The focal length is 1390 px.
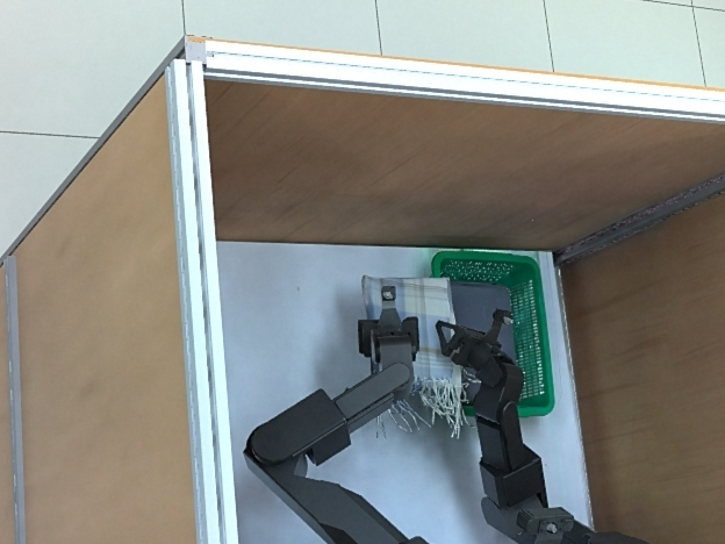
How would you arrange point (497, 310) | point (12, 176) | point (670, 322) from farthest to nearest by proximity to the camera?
point (12, 176)
point (670, 322)
point (497, 310)

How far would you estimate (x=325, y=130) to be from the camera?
223.6cm

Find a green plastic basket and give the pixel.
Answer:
(526, 409)

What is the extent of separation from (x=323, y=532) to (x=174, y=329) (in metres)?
0.665

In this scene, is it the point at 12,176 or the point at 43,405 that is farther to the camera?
the point at 12,176

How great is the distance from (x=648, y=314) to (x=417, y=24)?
4.920 feet

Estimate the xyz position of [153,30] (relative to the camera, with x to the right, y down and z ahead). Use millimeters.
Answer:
(-558, -645, 3717)

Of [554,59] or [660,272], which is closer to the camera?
[660,272]

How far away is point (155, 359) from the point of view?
190.0 centimetres

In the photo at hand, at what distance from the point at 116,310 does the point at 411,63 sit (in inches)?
22.38

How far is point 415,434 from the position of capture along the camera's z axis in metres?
2.896

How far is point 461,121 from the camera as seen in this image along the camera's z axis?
226.0 cm

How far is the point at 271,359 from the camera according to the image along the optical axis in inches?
109.96

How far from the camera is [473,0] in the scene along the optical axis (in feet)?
13.877

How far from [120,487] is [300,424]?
1.543 feet

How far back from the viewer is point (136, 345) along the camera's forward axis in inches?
77.80

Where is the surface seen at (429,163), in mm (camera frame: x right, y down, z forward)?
(118, -192, 2458)

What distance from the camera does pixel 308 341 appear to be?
2.841 m
